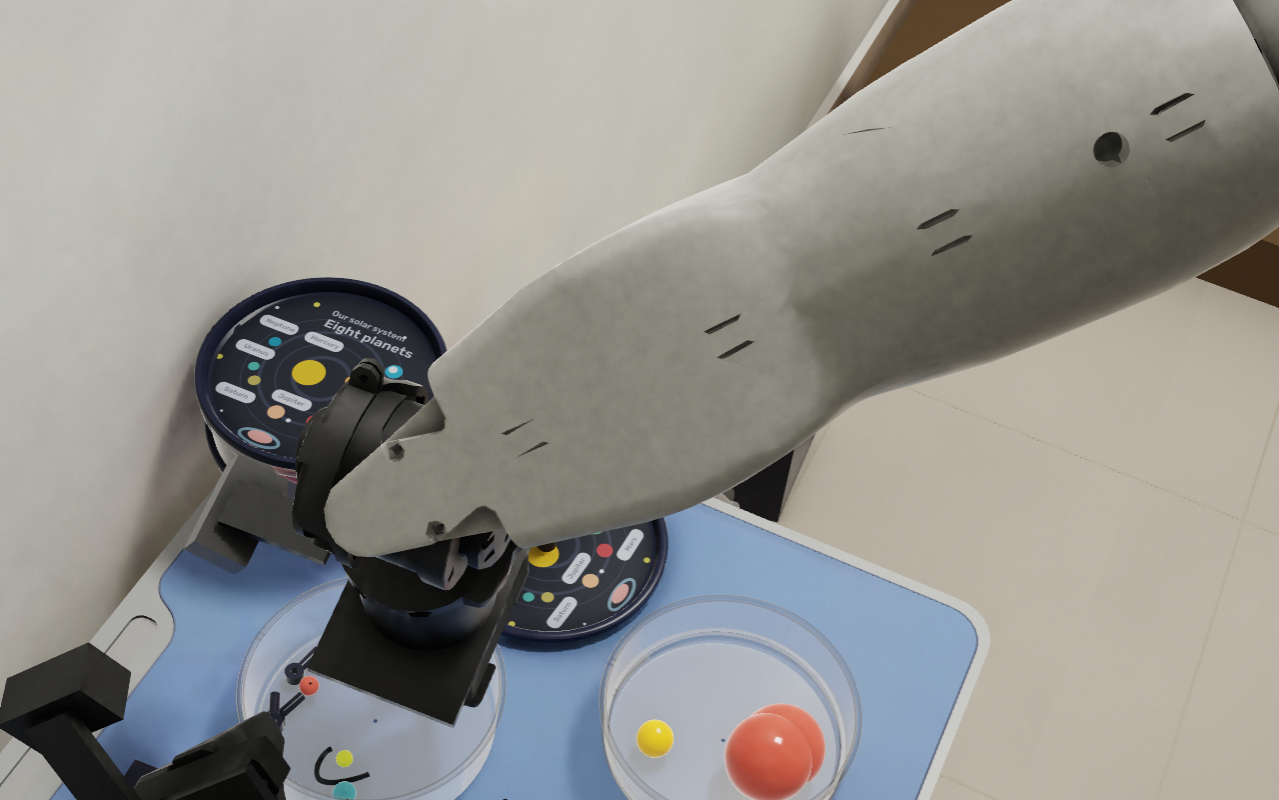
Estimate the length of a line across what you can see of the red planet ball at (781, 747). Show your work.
True size ~ 4.9 cm
Endpoints: (733, 784), (816, 722)
Size in pixels = sqrt((816 - 733)**2 + (784 - 722)**2) = 104 px
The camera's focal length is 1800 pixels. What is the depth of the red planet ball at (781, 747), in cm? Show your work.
Depth = focal length * true size / size in pixels = 1800 * 4.9 / 104 = 84.8 cm
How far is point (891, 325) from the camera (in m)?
0.562
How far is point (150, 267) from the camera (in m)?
0.838
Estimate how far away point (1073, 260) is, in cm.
54.5
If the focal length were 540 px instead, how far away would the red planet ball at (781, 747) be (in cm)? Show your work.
Depth = focal length * true size / size in pixels = 540 * 4.9 / 104 = 25.4 cm
